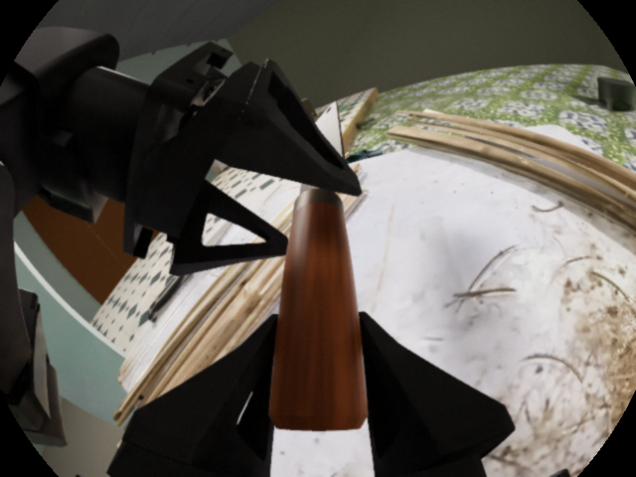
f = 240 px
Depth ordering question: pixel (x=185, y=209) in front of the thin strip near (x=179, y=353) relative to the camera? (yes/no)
yes
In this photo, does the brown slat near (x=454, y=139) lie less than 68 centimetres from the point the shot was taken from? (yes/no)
yes
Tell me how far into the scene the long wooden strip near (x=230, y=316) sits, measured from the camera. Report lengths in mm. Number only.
257
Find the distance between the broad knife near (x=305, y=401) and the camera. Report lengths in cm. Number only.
6.2
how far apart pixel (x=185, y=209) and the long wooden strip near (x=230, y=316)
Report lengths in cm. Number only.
20.8
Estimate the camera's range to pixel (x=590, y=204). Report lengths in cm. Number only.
13.5
